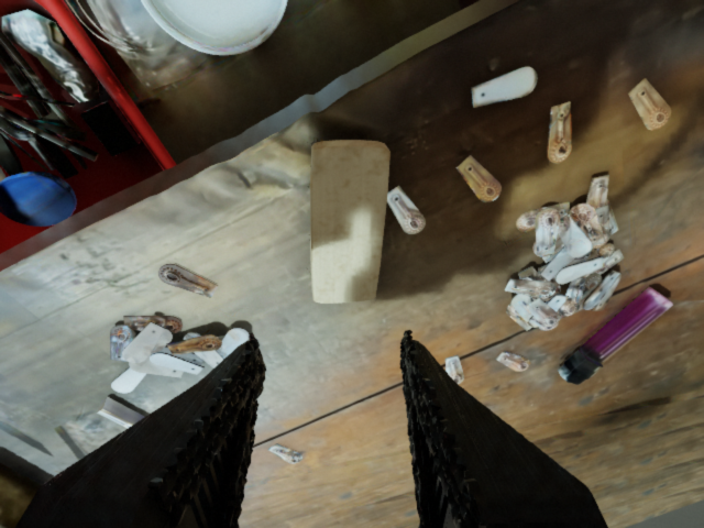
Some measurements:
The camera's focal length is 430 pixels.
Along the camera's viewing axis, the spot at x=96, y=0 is 27.6 centimetres out.
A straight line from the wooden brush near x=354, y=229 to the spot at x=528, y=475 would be 12.1 centimetres long.
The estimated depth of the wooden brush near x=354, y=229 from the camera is 18.1 centimetres.
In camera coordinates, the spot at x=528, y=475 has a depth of 7.6 centimetres.
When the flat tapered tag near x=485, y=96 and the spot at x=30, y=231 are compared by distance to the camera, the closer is the flat tapered tag near x=485, y=96.
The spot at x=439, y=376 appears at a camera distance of 11.3 centimetres.
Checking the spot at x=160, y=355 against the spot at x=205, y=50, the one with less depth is the spot at x=160, y=355.
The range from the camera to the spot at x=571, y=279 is 24.0 centimetres.
